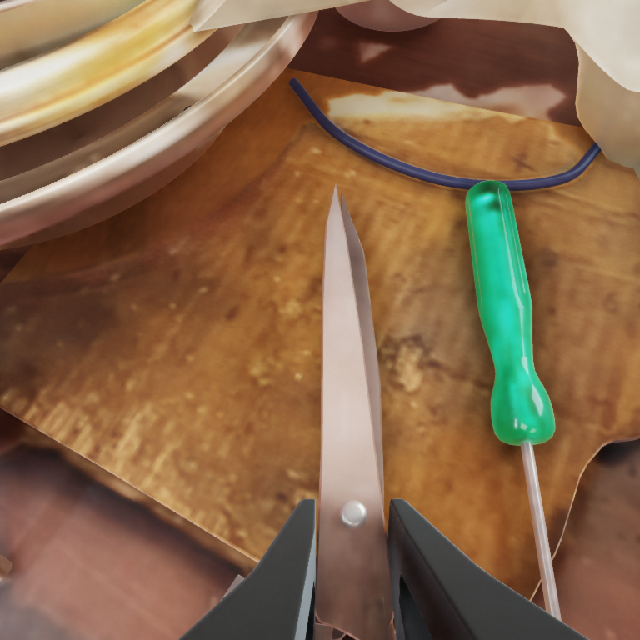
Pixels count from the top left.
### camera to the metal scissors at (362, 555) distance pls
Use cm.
I'd estimate 10.0 cm.

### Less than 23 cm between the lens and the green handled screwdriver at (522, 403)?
Yes

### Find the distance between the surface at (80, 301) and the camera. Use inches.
Close to 6.3 in.

